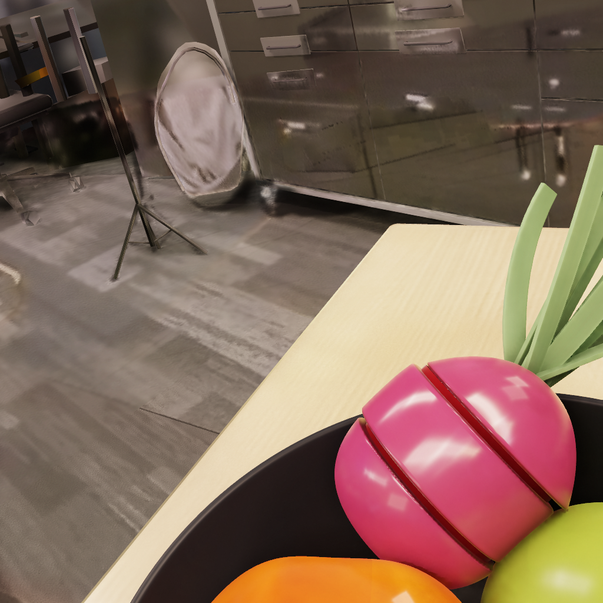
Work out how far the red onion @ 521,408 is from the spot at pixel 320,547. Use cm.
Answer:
8.4 cm.
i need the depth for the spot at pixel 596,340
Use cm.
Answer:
19.4 cm.
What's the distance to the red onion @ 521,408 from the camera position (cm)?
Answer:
17.4 cm.
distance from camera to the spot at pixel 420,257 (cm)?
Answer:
43.1 cm.
